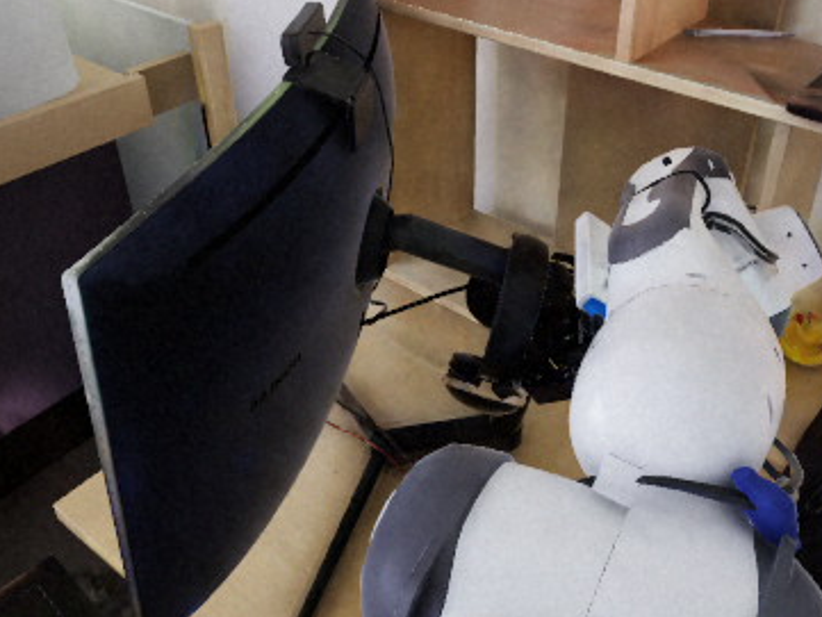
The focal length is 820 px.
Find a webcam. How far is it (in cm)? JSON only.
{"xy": [335, 73], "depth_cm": 78.5}
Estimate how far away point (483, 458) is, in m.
0.39
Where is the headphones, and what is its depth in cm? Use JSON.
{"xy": [513, 308], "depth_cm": 87.9}
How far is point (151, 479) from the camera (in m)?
0.62
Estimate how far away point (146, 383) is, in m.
0.57
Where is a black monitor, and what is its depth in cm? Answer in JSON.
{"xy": [233, 244], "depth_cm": 61.3}
